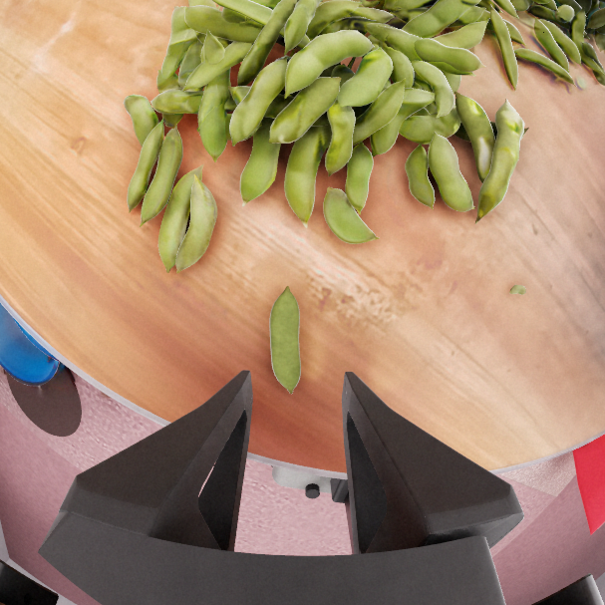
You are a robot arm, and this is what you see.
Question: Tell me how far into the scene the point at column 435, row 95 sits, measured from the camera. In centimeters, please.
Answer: 10.3 cm

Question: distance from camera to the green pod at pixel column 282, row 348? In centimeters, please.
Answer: 14.1 cm

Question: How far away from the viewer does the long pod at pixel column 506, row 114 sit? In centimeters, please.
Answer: 10.6 cm

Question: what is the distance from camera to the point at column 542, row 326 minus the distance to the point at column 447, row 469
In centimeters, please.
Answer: 9.9 cm

